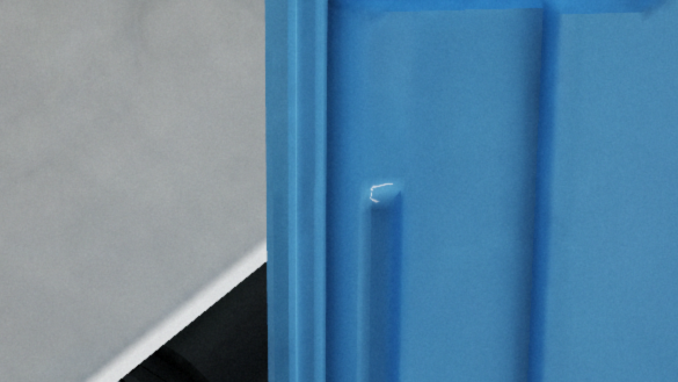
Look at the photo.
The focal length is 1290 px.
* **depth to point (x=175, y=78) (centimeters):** 30.5
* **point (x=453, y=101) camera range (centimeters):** 8.9
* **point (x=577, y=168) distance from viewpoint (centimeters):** 8.8
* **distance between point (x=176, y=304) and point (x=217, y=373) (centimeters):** 26.6
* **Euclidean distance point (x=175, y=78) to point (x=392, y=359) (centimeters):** 21.7
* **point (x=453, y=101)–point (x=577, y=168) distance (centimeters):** 1.0
